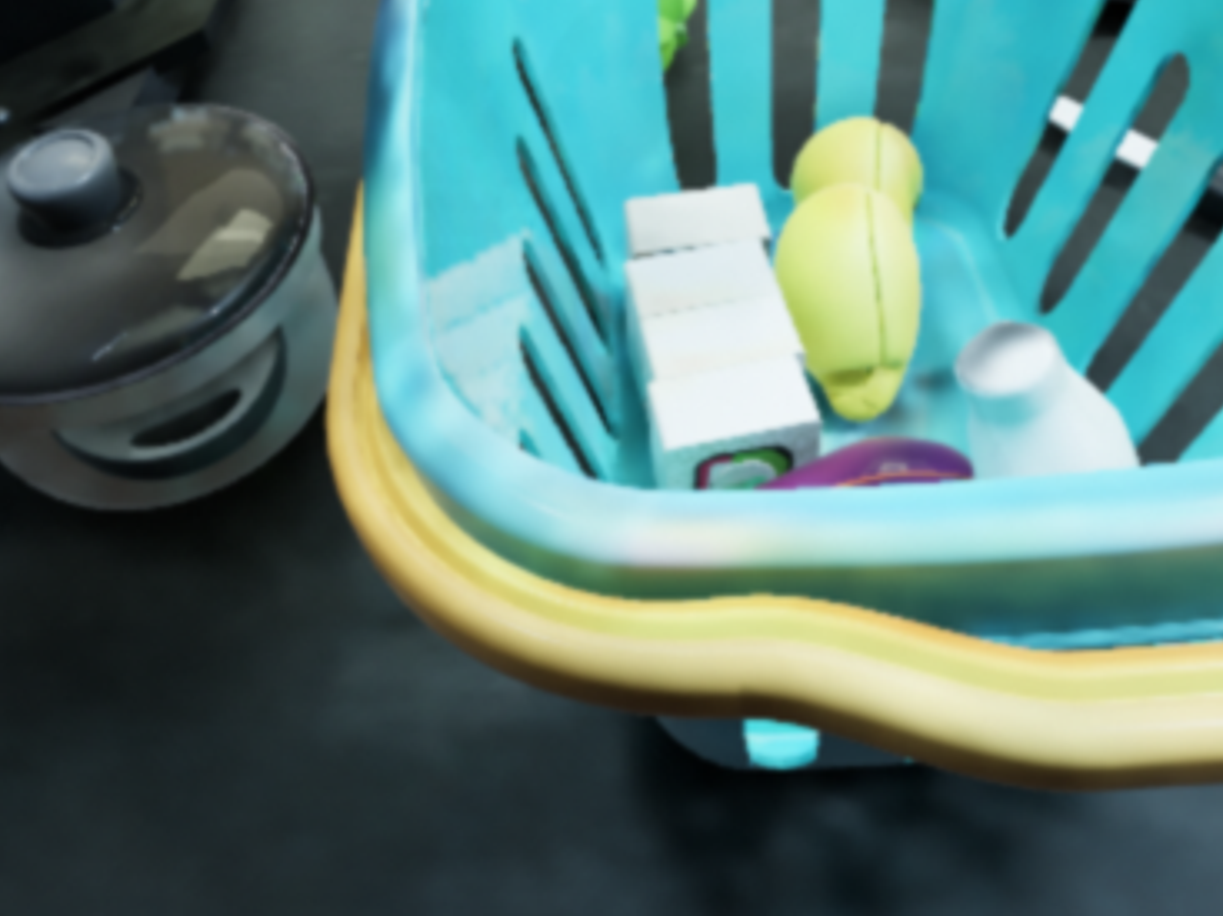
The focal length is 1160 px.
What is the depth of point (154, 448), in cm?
27.4
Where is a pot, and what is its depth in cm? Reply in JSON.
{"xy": [268, 394], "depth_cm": 28.5}
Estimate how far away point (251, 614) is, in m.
0.301
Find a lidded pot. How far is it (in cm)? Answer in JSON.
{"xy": [94, 251], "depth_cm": 28.7}
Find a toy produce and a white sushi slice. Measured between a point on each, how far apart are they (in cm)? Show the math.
Toy produce: at (851, 204), depth ≈ 28.4 cm
White sushi slice: at (698, 351), depth ≈ 28.2 cm
Difference in the image plane ≈ 5.2 cm
Depth difference = 28.4 − 28.2 = 0.2 cm
Straight-line distance = √(difference in the image plane² + depth difference²) = √(5.2² + 0.2²) = 5.2 cm
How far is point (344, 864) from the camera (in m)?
0.256
